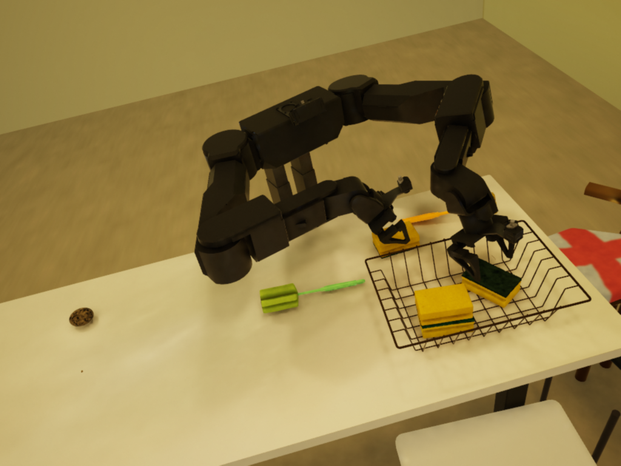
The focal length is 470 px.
nearer item, the green bottle brush at 282,295 vs the point at 144,448:
The point at 144,448
the black wire rack at 403,347 camera range:
0.868 m
closer to camera (the point at 33,298 vs the point at 319,190):
The point at 319,190
greater camera distance (the wooden chair at 609,195, the point at 277,215):
The wooden chair at 609,195
